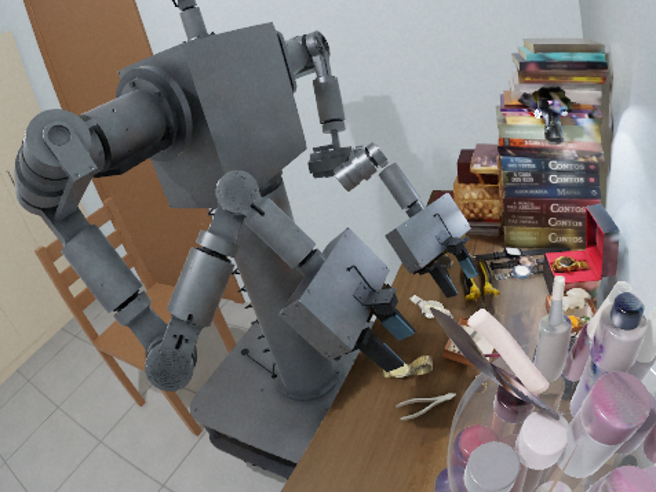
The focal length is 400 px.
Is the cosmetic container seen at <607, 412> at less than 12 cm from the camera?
no
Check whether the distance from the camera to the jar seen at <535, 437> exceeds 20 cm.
yes
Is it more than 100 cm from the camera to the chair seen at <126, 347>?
yes
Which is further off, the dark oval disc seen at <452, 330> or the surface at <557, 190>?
I think the surface at <557, 190>.
